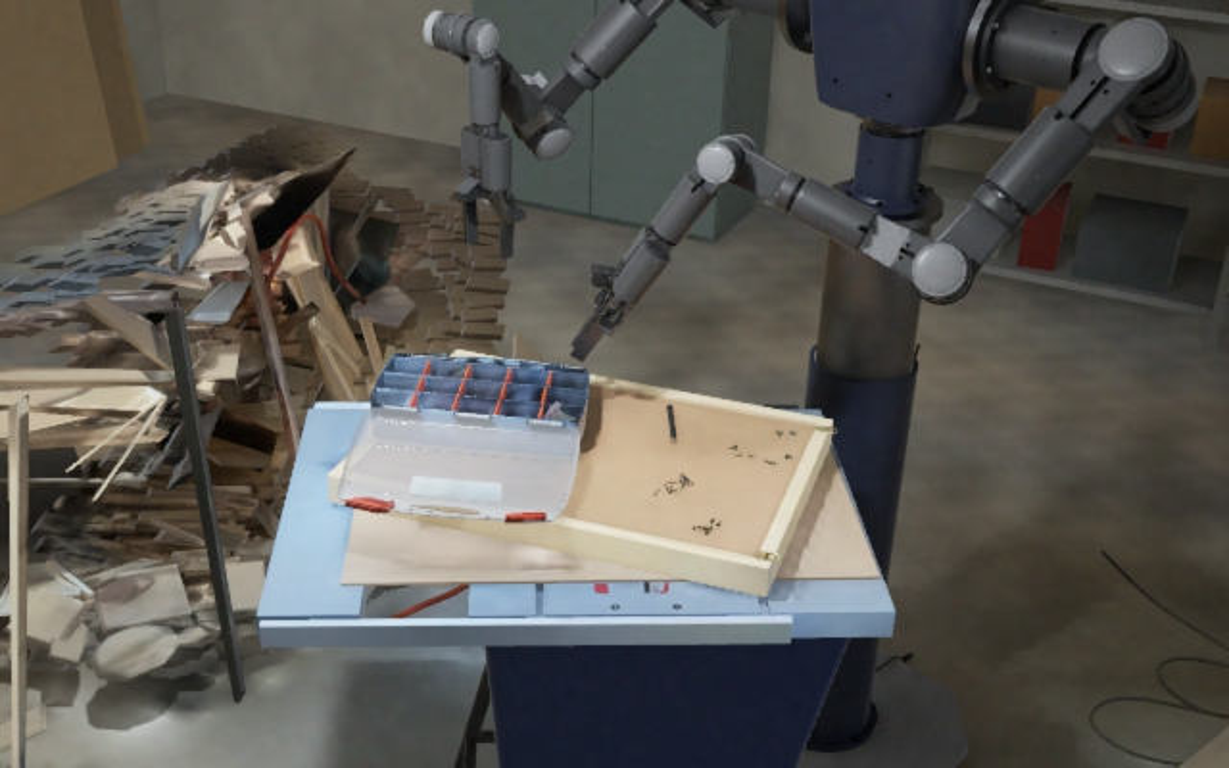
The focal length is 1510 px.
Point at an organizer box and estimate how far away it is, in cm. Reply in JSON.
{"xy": [438, 434], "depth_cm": 200.3}
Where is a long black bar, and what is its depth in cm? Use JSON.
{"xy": [191, 461], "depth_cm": 262.3}
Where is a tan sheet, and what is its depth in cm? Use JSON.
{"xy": [481, 557], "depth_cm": 188.9}
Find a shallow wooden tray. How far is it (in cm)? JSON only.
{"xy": [757, 542], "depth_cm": 187.7}
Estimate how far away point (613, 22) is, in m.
2.432
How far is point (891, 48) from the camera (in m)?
2.157
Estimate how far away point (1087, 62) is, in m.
2.003
